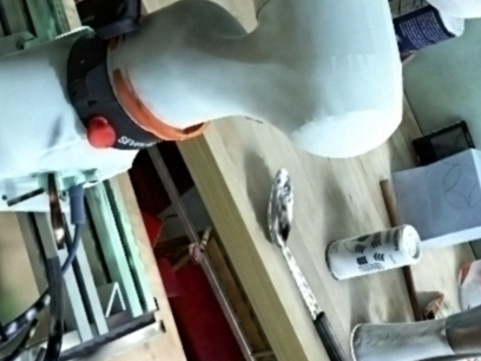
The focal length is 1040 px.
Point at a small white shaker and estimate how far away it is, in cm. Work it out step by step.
Location: (373, 254)
Endpoints: (360, 236), (369, 273)
Span in pixels = √((369 - 360)² + (273 - 236)²) = 38 px
Real span ≈ 4.7 cm
Depth = focal length × real span / span in pixels = 1040 × 4.7 / 38 = 128.6 cm
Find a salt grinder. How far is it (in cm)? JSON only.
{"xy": [404, 343], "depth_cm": 125.5}
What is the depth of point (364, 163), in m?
1.457
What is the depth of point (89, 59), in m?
0.932
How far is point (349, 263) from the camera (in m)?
1.283
